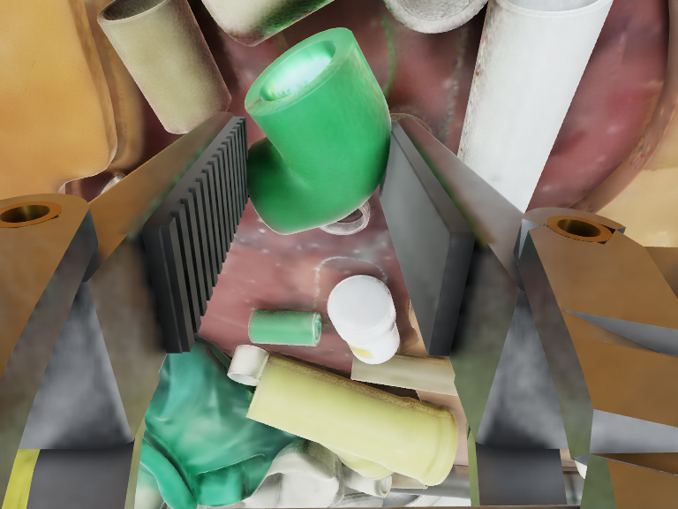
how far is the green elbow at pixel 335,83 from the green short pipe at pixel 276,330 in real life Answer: 19.6 centimetres
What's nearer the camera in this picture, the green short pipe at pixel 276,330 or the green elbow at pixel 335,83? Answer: the green elbow
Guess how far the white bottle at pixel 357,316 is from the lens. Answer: 21.0 centimetres
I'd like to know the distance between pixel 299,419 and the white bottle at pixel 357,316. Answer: 12.7 centimetres
